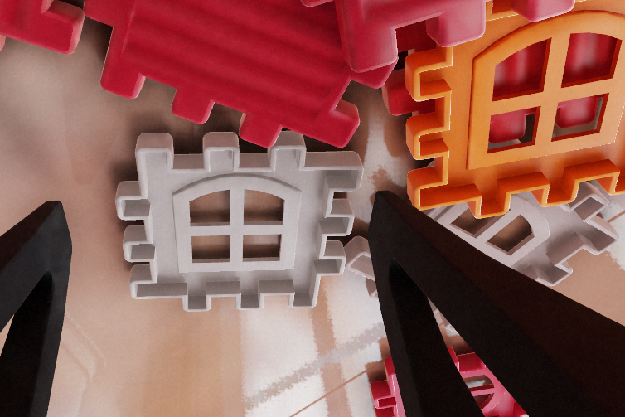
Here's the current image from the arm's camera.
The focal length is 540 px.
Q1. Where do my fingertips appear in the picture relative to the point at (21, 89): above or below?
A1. below

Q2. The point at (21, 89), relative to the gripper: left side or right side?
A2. left

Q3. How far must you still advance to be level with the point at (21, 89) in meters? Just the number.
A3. 0.010

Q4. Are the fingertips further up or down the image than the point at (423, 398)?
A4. up

